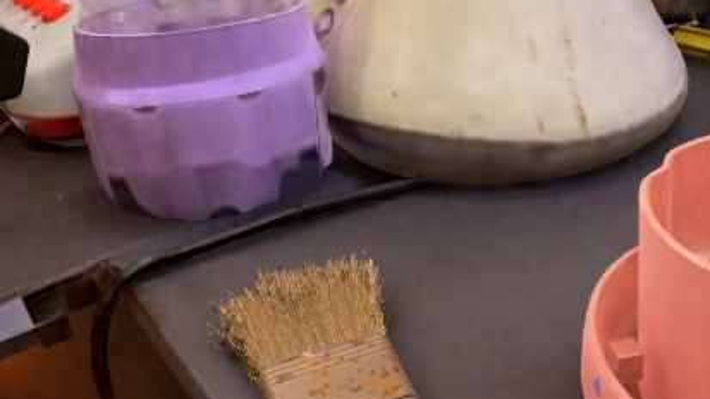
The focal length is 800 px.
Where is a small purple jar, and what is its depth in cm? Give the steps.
Location: (231, 92)
Edge pixels: (82, 127), (321, 99)
Size in the image = sqrt((321 - 82)^2 + (127 - 99)^2) = 241 px
Physical size: about 10.4 cm
Depth = focal length * physical size / size in the image = 800 * 10.4 / 241 = 34.5 cm
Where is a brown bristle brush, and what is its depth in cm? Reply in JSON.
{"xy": [306, 362], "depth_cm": 24.0}
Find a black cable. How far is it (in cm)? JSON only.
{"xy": [98, 375], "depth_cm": 31.3}
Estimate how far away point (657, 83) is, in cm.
37.9
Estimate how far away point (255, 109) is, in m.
0.338
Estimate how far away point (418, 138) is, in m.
0.350
